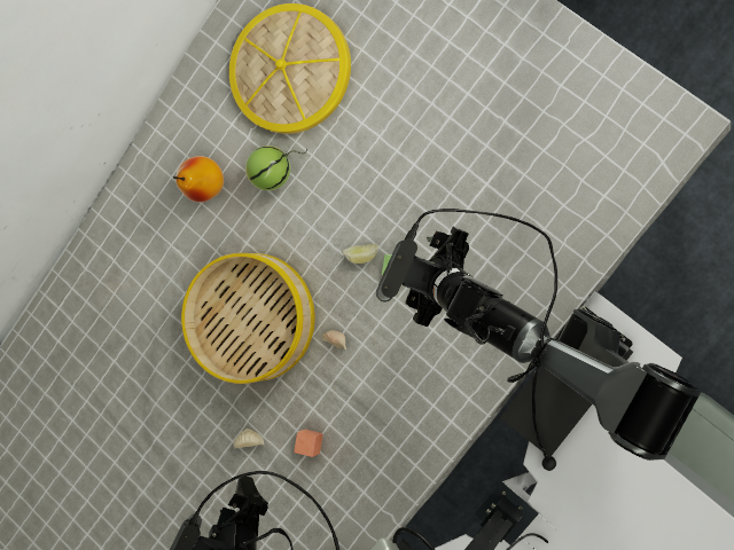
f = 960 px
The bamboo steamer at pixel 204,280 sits 1.65 meters from the camera.
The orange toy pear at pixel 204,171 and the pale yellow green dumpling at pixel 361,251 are 0.30 meters apart.
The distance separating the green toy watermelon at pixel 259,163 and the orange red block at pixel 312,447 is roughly 0.48 meters.
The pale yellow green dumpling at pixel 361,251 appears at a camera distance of 1.56 meters.
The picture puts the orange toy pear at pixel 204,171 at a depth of 1.61 meters.
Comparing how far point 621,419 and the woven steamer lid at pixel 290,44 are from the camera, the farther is the woven steamer lid at pixel 290,44.
